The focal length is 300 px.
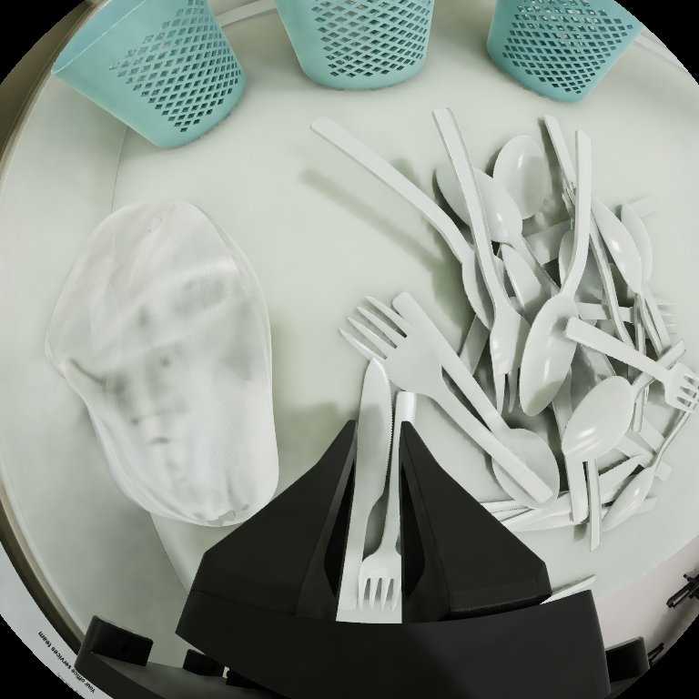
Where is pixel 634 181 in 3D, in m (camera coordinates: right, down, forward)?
(0.197, -0.116, 0.118)

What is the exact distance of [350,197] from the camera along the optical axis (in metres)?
0.140

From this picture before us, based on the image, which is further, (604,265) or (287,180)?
(287,180)

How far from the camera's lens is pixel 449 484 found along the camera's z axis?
6.4 centimetres

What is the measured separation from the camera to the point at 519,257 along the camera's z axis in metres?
0.116

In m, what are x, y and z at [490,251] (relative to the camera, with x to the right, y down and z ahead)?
(0.059, -0.041, 0.112)

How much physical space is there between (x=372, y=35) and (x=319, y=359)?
17.1cm

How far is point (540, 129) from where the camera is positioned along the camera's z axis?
0.413 ft

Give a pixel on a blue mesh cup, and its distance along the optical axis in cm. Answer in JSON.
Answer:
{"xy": [211, 98], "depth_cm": 12.4}

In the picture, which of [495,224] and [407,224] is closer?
[495,224]

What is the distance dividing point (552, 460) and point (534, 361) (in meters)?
0.055

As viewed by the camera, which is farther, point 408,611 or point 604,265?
point 604,265

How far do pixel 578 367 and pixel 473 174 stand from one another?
0.104 m

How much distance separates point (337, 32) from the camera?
0.089 metres

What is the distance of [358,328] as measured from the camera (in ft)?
0.448

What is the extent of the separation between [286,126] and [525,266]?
0.504 feet

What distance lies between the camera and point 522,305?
11.8 cm

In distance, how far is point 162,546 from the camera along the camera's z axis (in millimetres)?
159

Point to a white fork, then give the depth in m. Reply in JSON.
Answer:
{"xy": [371, 568], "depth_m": 0.141}
